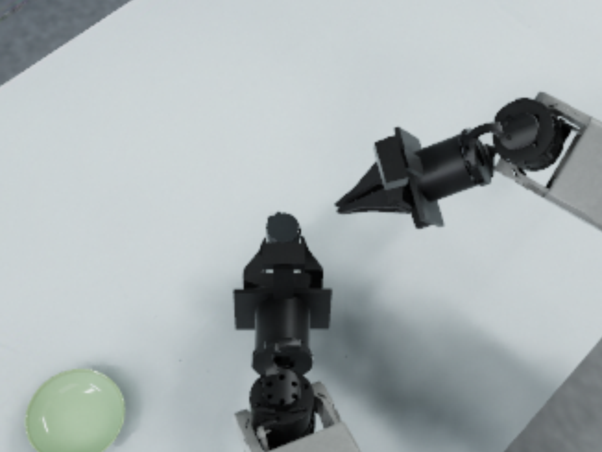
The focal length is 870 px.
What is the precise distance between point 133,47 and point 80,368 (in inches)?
17.30

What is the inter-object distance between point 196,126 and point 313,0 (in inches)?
10.22

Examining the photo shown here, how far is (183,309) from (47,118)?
313mm

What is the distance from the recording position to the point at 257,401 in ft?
2.752

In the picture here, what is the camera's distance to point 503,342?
3.321 feet

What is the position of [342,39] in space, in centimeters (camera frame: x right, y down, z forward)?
(5.8, -25.7, 120.2)

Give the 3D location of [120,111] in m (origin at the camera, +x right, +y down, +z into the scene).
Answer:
(-0.227, -0.146, 1.141)

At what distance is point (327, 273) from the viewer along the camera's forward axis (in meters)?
1.047

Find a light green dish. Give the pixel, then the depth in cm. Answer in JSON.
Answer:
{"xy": [78, 397], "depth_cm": 97.2}

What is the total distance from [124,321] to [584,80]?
68.9 cm

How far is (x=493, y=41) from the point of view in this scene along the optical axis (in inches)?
47.56

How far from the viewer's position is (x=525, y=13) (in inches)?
48.50

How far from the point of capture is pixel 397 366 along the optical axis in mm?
998

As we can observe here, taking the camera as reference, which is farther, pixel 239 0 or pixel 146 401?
pixel 239 0

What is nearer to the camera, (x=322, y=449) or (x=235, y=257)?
(x=322, y=449)

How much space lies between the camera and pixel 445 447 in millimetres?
958

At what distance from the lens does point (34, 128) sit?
1.127 m

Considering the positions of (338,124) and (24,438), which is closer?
(24,438)
